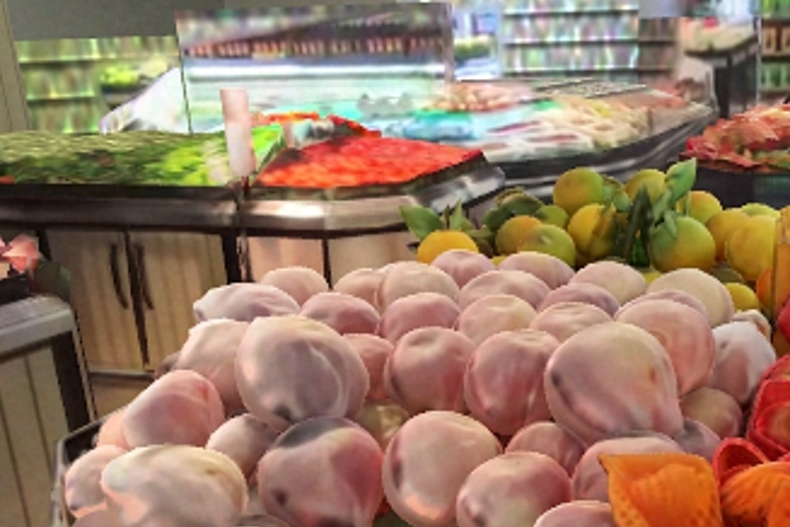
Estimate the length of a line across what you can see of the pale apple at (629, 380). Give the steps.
Actual size ≈ 9.6 cm
Opposite edges: (546, 390), (675, 375)
Apparent size = sqrt((675 - 546)^2 + (390 - 375)^2) = 130 px
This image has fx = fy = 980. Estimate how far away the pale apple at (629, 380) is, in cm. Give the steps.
Distance from the camera = focal length * actual size / apparent size = 980 * 9.6 / 130 = 72.4 cm
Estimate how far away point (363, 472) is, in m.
0.720
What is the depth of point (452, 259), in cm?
106.2
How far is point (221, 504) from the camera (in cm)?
69.8
